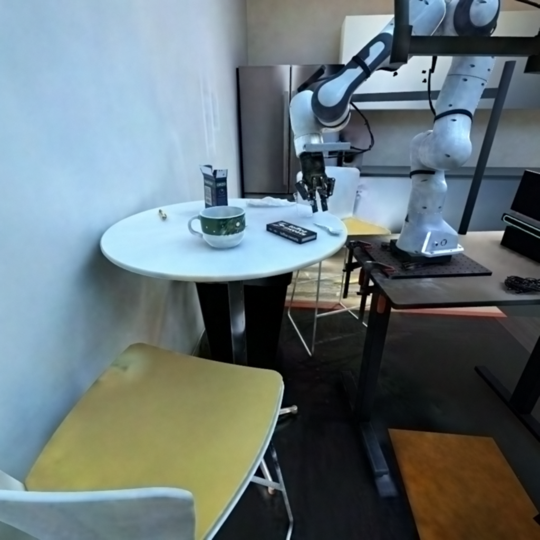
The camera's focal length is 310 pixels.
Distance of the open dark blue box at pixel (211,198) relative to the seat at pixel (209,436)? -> 757 mm.
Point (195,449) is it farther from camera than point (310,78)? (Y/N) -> N.
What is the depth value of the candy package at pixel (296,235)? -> 842 mm.
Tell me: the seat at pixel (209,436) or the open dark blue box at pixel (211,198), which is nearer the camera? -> The seat.
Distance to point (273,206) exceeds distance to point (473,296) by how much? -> 310 mm.
